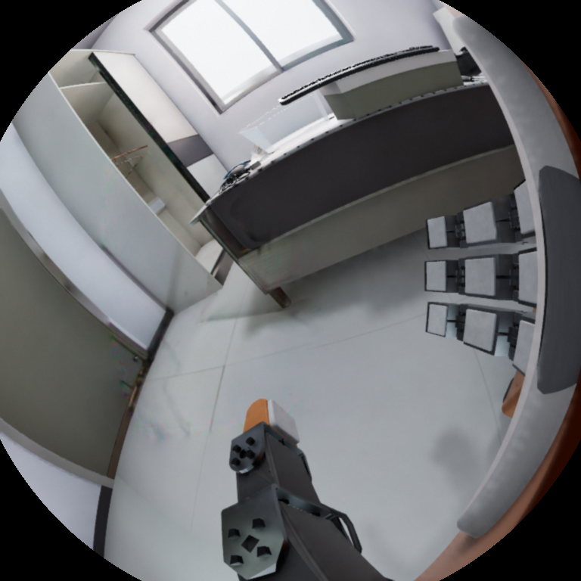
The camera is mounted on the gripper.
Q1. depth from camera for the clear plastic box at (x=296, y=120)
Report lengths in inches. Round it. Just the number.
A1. 23

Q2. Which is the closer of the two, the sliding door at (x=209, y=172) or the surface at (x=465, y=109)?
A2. surface at (x=465, y=109)

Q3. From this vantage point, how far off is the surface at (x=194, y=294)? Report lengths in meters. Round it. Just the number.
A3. 1.33

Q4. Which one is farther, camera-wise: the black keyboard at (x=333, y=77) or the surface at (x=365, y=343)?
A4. surface at (x=365, y=343)

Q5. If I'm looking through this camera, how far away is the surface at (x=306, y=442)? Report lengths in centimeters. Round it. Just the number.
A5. 46

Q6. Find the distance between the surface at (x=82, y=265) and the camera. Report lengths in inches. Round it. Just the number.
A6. 37

